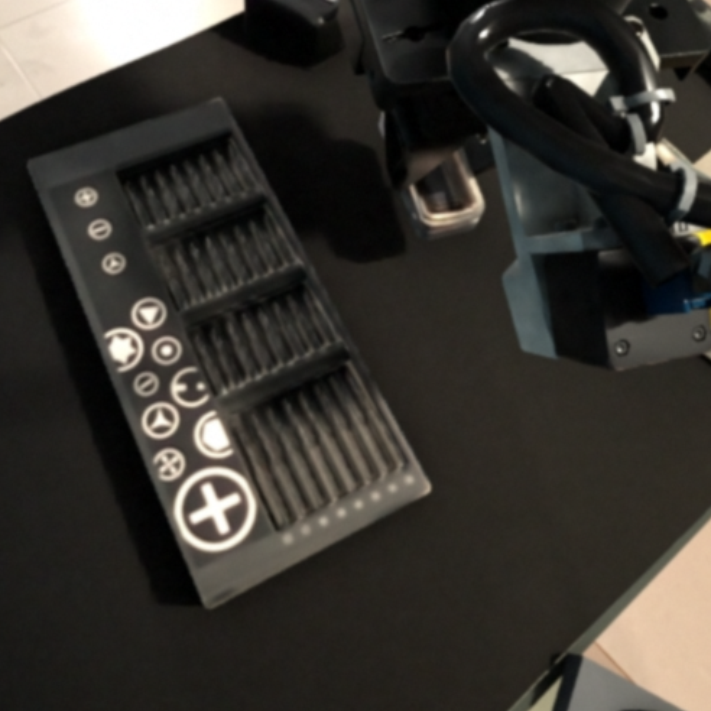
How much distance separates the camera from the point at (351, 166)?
13.0 inches.
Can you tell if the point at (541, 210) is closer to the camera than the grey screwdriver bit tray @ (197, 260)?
Yes.
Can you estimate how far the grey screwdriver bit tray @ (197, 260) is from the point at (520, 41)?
6.0 inches.
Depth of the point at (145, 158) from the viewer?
11.3 inches.
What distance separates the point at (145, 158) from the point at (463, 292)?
6.1 inches.
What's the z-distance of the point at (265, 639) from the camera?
10.2 inches.
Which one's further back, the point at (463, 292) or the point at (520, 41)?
The point at (463, 292).
